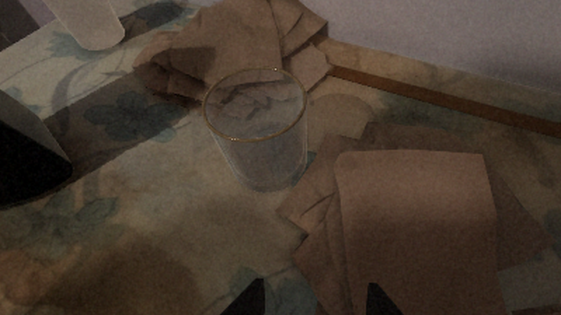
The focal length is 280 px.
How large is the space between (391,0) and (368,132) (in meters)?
0.18

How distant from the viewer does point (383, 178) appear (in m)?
0.27

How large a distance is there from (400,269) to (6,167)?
358 mm

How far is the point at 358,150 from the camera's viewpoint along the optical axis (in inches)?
12.08

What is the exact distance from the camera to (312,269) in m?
0.24

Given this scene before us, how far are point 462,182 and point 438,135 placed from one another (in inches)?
2.72

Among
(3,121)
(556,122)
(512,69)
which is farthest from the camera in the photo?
(512,69)

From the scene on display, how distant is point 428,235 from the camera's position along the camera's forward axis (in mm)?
236

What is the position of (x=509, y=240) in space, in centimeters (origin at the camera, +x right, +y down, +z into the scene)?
(20.4, 7.3, 23.1)

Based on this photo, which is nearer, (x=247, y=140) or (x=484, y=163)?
(x=247, y=140)

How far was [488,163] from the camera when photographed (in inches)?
10.80

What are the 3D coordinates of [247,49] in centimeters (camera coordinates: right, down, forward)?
(-4.3, -15.1, 40.2)

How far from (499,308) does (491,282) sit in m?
0.02

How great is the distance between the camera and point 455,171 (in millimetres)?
266

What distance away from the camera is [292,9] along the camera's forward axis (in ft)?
1.38

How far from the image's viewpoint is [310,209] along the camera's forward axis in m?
0.27

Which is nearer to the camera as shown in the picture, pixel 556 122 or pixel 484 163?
pixel 484 163
